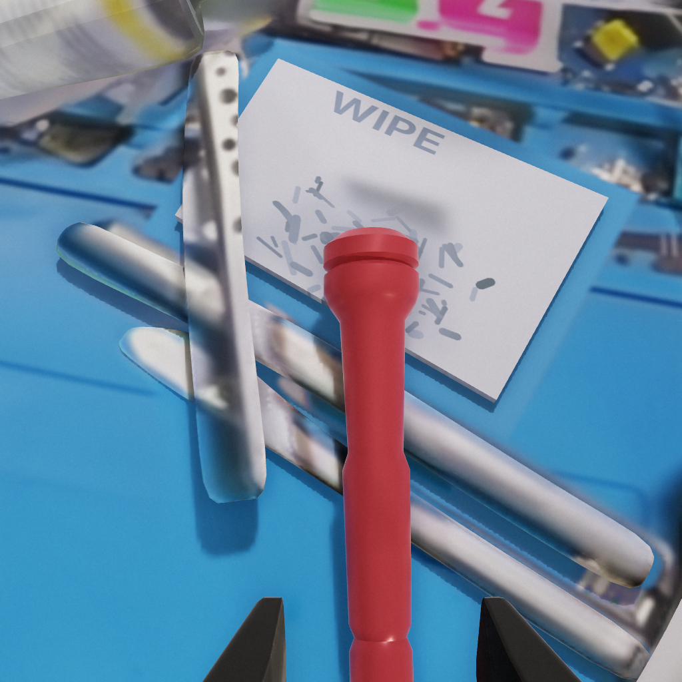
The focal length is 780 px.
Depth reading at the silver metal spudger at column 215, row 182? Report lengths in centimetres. 15.0 cm
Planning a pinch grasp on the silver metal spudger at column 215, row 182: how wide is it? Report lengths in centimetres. 1.1 cm
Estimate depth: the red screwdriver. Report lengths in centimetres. 12.0 cm
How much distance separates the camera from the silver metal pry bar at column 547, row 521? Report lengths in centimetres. 13.0 cm
